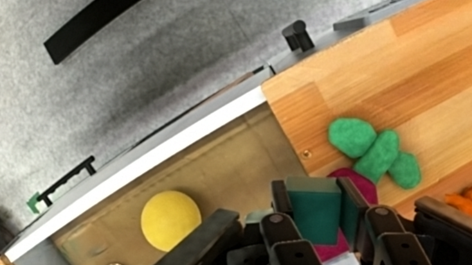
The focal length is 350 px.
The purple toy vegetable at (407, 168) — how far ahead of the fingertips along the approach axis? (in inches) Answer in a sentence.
Ignoring sideways offset, the purple toy vegetable at (407, 168) is ahead of the fingertips along the gripper's pointing direction by 2.9 in.
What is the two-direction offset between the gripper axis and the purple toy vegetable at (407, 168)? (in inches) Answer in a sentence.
In the end effector's frame, pointing the fingers straight at the purple toy vegetable at (407, 168) calls for a shift of 3.5 in right and 0.6 in down.
